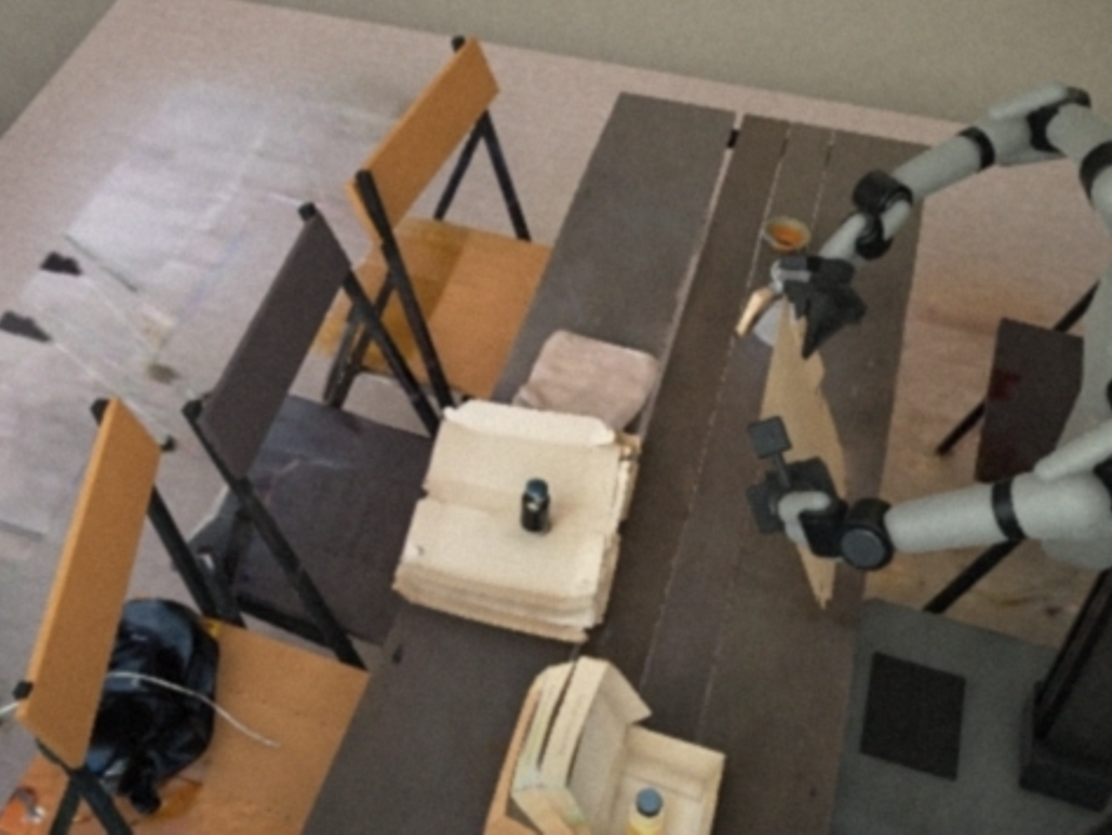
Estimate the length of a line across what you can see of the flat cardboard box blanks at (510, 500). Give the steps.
Actual size ~ 26.7 cm
Endpoints: (423, 484), (606, 518)
Size in the image = sqrt((606 - 423)**2 + (518 - 484)**2) = 186 px
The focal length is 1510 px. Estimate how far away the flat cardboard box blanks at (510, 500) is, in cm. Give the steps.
Distance from the camera = focal length * actual size / size in the image = 1510 * 26.7 / 186 = 216.8 cm
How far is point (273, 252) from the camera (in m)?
3.647
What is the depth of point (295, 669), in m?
2.289
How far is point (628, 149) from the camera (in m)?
2.846
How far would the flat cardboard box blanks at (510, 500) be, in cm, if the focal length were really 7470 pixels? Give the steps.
Distance from the camera = focal length * actual size / size in the image = 7470 * 26.7 / 186 = 1072.3 cm
